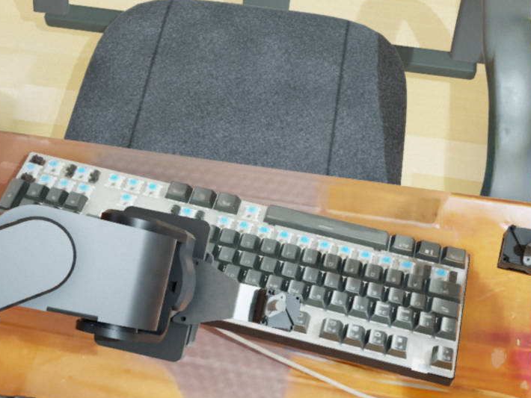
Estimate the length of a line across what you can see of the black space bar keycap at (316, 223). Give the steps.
Actual size ≈ 11.8 cm
Edge pixels: (265, 212), (389, 241)
Size in the image = sqrt((389 - 265)^2 + (241 - 212)^2) = 127 px
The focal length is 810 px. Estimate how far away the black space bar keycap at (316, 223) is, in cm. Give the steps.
Distance = focal length * actual size / size in the image = 810 * 11.8 / 127 = 75.3 cm
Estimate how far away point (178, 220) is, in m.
0.580
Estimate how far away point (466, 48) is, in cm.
116.3
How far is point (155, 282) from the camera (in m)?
0.480
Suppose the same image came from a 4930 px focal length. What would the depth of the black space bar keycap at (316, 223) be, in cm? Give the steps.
Distance = focal length * actual size / size in the image = 4930 * 11.8 / 127 = 458.1 cm
